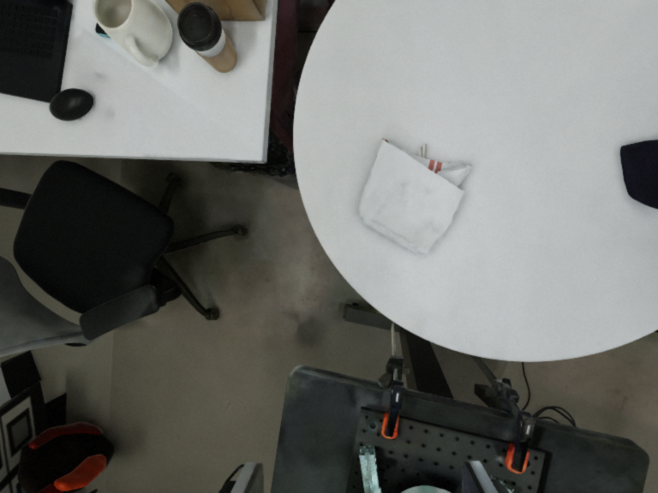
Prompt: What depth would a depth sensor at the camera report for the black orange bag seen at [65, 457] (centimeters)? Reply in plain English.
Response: That's 139.1 centimetres.

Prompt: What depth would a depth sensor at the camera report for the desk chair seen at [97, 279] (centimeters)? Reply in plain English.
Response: That's 104.2 centimetres.

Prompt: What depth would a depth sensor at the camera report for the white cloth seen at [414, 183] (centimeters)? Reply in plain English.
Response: That's 57.5 centimetres.

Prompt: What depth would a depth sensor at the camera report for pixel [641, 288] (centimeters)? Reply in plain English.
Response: That's 53.0 centimetres.

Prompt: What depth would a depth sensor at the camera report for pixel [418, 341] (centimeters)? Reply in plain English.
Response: That's 99.4 centimetres.

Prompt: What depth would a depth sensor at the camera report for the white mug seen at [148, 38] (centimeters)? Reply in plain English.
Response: That's 63.5 centimetres.

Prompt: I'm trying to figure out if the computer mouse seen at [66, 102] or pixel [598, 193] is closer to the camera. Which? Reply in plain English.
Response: Pixel [598, 193] is closest.

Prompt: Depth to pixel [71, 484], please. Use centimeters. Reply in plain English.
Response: That's 122.8 centimetres.

